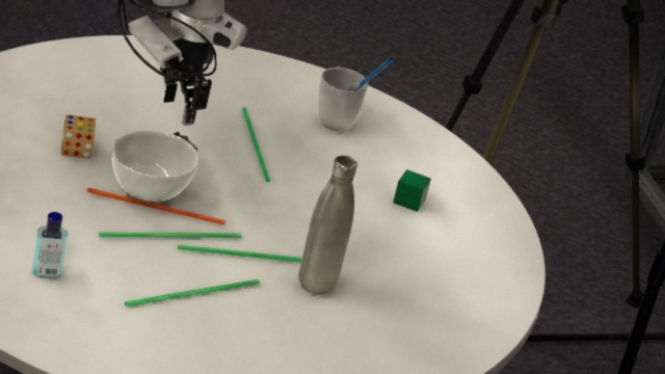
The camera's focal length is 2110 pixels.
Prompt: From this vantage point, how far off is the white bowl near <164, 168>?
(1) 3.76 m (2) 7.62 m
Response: 1

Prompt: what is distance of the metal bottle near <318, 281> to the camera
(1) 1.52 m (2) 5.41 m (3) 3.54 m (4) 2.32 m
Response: 3

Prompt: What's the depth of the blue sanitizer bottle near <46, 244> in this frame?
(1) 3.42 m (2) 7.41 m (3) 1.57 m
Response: 1

